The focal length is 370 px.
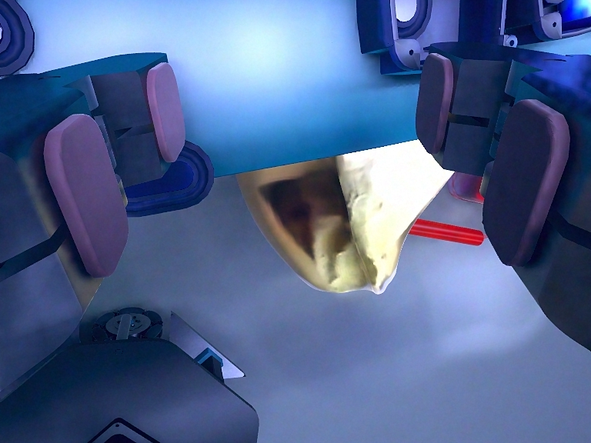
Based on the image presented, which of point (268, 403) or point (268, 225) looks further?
point (268, 403)

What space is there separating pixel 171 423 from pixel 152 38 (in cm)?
80.1

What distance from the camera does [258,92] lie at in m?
0.166

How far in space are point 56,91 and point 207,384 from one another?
0.779m

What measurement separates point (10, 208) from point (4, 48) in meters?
0.119

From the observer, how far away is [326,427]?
125.8 centimetres

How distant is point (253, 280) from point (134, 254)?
313 mm

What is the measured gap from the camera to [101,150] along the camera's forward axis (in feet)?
0.247

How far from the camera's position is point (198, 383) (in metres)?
0.746

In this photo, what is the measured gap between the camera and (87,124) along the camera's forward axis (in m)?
0.070

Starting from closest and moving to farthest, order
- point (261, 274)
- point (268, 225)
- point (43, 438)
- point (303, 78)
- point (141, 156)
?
point (141, 156) < point (303, 78) < point (268, 225) < point (43, 438) < point (261, 274)

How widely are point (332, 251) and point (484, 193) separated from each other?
0.552 meters

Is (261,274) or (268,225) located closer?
(268,225)

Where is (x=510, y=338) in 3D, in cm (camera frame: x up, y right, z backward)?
(-45.0, 83.1, -142.2)

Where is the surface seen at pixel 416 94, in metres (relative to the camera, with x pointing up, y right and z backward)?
(0.066, 0.063, -0.190)

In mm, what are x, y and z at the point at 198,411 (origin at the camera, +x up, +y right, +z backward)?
(-396, -201, -765)

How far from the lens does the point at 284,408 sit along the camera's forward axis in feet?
3.863

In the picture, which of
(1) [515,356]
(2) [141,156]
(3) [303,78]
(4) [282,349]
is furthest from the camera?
(1) [515,356]

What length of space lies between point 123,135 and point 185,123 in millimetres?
53

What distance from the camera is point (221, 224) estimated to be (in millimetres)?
942

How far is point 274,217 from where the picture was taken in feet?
2.019

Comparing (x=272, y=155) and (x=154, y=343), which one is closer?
(x=272, y=155)

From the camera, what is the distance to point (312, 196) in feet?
2.043
